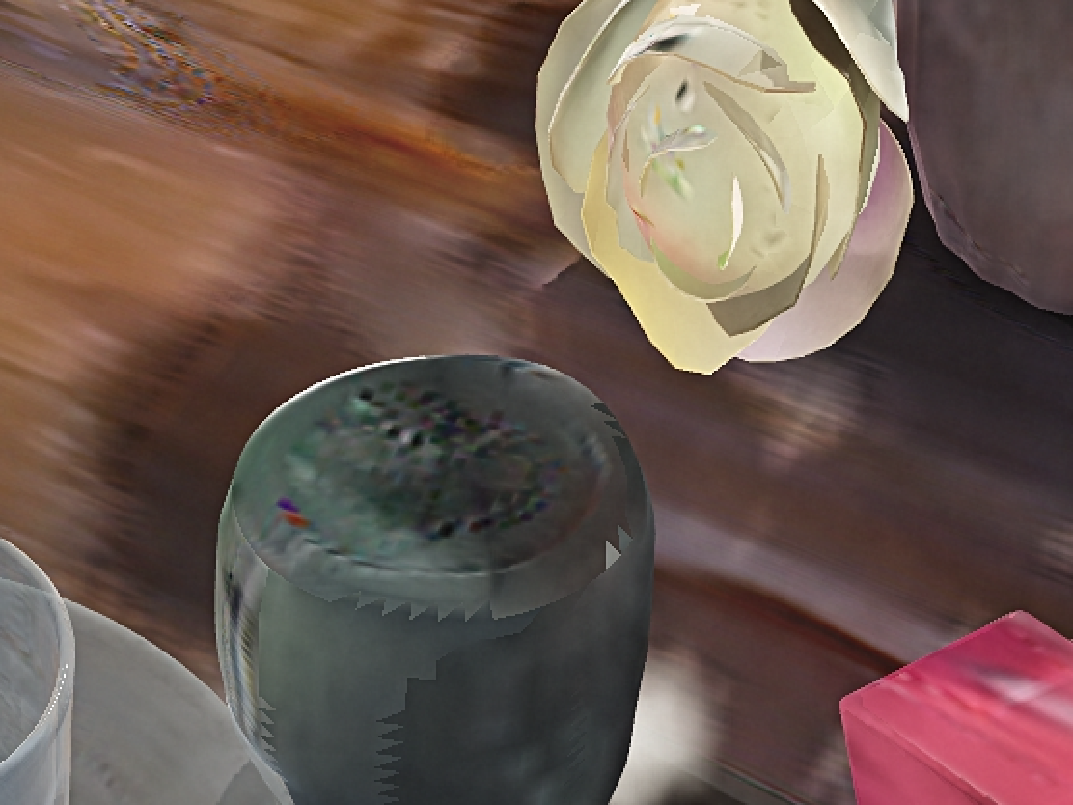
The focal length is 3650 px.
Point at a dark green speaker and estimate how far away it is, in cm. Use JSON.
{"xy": [431, 620], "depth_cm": 76.2}
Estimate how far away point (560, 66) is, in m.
0.760
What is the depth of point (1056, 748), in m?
0.808
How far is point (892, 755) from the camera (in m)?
0.807
